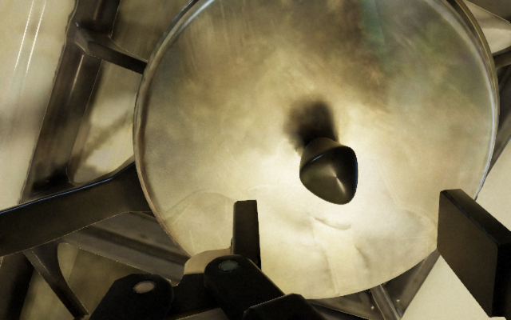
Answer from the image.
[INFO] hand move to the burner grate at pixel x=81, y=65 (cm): left 12.1; up 2.7; forward 14.5
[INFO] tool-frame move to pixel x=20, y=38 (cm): left 15.4; up 4.1; forward 14.8
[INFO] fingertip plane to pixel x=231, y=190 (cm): 5.1
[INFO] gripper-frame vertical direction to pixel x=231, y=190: down
